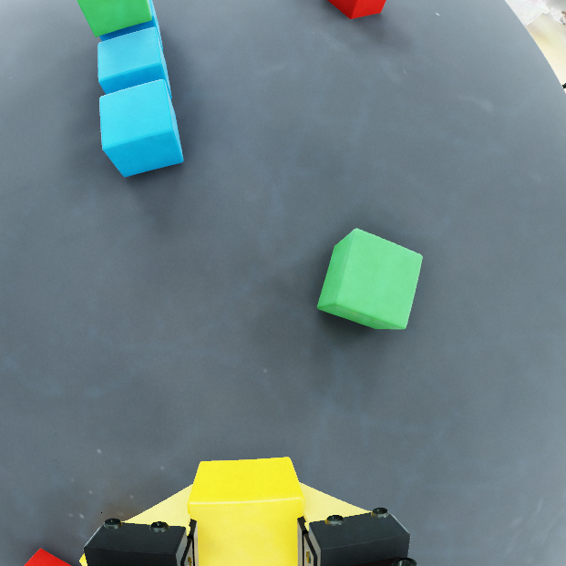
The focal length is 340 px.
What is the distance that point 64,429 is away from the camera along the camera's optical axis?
127mm

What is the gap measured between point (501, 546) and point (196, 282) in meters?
0.253

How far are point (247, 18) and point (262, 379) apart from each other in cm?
20.6

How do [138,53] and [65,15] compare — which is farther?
[65,15]

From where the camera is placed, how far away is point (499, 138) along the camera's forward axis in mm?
179

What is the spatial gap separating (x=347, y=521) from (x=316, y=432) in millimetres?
81

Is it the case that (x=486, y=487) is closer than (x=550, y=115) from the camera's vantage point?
Yes

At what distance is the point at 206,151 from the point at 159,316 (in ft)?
0.263

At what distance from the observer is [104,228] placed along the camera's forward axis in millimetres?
142

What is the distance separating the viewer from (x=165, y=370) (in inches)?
5.43

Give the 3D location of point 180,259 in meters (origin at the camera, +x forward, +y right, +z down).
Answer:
(0.145, -0.044, -0.011)

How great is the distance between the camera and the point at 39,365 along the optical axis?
0.425 ft

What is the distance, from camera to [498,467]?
0.502ft

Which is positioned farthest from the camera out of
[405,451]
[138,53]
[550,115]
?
[550,115]

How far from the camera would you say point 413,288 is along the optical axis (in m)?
0.125

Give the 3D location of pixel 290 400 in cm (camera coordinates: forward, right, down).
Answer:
(14.3, 0.4, 5.1)

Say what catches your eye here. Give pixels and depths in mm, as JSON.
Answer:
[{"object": "green cube", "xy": [373, 287], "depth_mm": 123}, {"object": "yellow cube", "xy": [247, 539], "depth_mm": 70}, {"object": "blue cube", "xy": [135, 122], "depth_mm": 120}]

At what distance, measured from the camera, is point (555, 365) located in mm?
166
